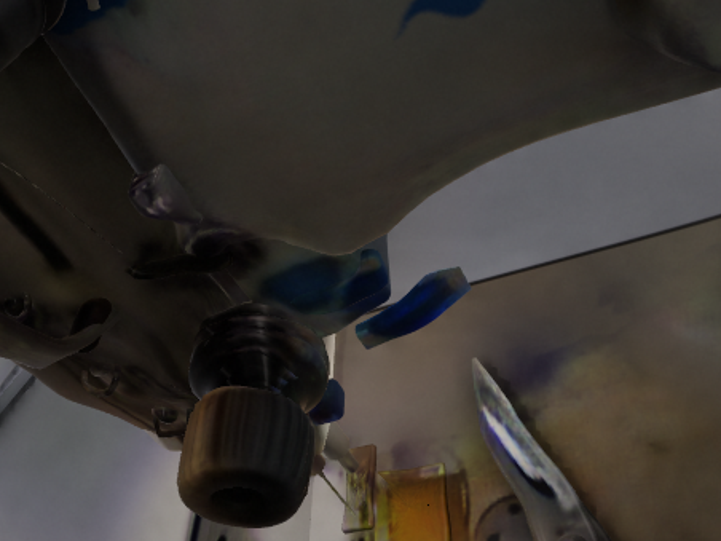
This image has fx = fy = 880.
viewer distance to point x=163, y=99: 0.128 m.
point x=546, y=134 depth: 0.134 m.
point x=310, y=160 distance to camera: 0.132 m.
point x=271, y=501 camera depth: 0.146 m.
point x=286, y=311 distance from viewpoint: 0.161 m.
distance camera to point x=238, y=294: 0.166 m.
point x=257, y=455 distance from lens: 0.140 m.
